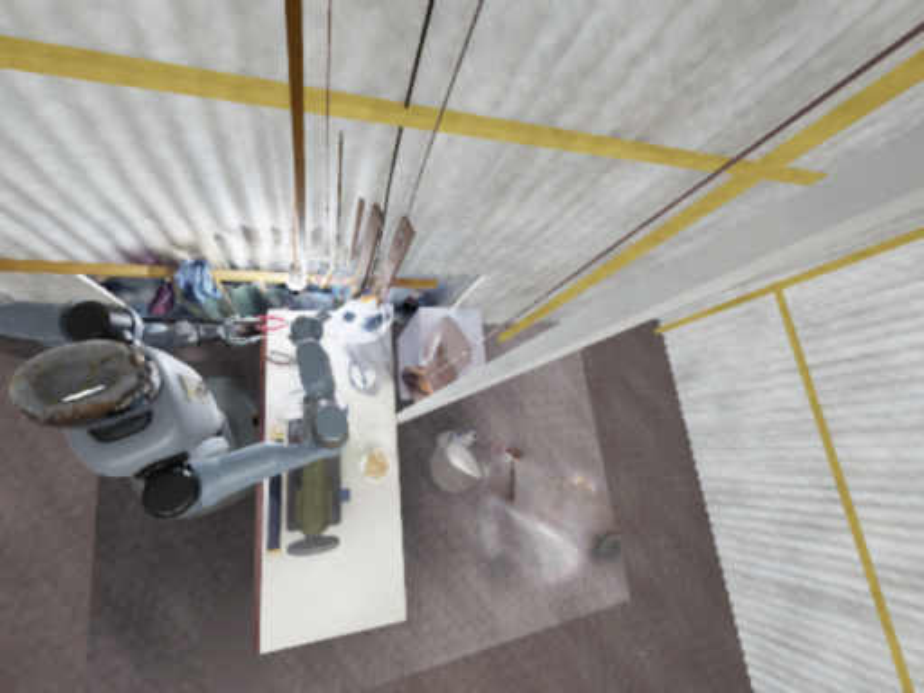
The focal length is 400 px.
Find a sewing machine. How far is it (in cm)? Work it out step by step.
Position in the image: (318, 493)
Endpoints: (287, 504), (341, 504)
Apparent size = 341 - 287 = 54 px
Actual size ≈ 17.7 cm
Distance from the camera = focal length · actual size / apparent size = 400 · 17.7 / 54 = 131.1 cm
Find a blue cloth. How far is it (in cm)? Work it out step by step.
Position in the image: (195, 291)
Endpoints: (191, 263), (201, 304)
Apparent size = √((201 - 191)² + (304 - 263)²) = 42 px
Actual size ≈ 14.8 cm
Distance from the camera = focal length · actual size / apparent size = 400 · 14.8 / 42 = 141.0 cm
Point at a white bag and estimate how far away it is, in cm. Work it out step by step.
Position in the image: (358, 331)
Endpoints: (359, 301), (363, 342)
Apparent size = √((363 - 359)² + (342 - 301)²) = 41 px
Actual size ≈ 15.0 cm
Distance from the camera = focal length · actual size / apparent size = 400 · 15.0 / 41 = 146.3 cm
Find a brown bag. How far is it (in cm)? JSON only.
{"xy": [415, 387], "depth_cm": 160.9}
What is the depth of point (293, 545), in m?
1.148
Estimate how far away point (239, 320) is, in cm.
132.3
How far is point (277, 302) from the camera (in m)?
1.602
